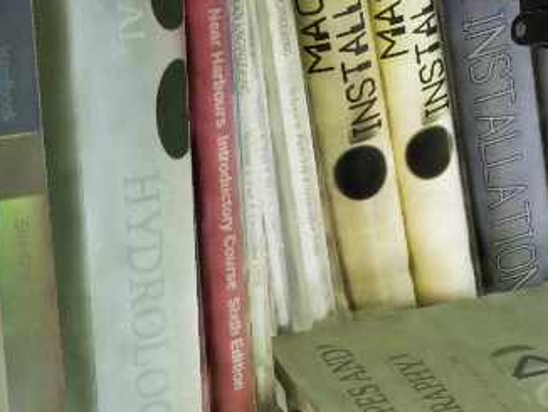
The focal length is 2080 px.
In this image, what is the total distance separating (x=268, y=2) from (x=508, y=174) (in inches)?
5.41

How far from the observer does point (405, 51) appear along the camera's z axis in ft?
2.712

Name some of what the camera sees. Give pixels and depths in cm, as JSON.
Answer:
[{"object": "cream volume", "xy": [422, 111], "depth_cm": 83.9}]

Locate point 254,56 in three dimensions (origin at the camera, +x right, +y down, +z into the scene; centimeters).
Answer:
(-0.7, -5.7, 79.6)

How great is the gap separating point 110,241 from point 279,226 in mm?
110

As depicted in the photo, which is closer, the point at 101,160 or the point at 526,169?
the point at 101,160

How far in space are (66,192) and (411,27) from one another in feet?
0.520

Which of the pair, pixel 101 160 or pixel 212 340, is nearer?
pixel 101 160

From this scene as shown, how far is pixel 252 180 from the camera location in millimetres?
774

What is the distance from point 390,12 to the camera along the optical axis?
0.819 m

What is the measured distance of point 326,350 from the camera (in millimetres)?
826

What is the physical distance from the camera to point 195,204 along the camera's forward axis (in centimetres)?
76.5

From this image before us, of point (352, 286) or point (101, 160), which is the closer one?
point (101, 160)

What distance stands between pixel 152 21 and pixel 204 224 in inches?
3.64

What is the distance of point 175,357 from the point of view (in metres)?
0.760

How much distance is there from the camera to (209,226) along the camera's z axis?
767mm

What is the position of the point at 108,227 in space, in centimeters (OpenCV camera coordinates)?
(-5.8, 0.8, 73.3)

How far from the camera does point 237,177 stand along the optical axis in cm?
76.6
